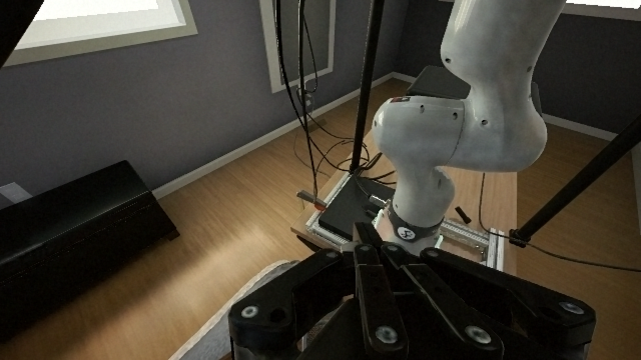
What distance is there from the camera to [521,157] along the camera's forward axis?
0.33m

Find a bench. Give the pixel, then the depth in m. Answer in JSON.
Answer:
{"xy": [52, 241], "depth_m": 1.033}

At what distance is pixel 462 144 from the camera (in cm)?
34.0

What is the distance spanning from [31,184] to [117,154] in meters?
0.39

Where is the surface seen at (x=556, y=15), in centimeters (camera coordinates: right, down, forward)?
(25.0, -17.4, 24.4)

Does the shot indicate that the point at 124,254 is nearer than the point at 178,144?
Yes

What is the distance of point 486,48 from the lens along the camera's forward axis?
10.36 inches

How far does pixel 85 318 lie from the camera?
1185mm

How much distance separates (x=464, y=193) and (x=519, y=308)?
859mm

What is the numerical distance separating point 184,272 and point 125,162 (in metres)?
0.77

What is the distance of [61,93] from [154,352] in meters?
1.35

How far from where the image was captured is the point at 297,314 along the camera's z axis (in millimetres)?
101

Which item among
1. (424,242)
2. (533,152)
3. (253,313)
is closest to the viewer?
(253,313)

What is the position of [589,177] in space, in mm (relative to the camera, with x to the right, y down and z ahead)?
(571, -5, 488)

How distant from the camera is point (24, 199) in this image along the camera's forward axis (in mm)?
1232

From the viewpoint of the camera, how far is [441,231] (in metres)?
0.69

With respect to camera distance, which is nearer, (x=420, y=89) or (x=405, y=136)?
(x=405, y=136)

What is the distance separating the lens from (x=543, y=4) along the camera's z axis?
0.23m
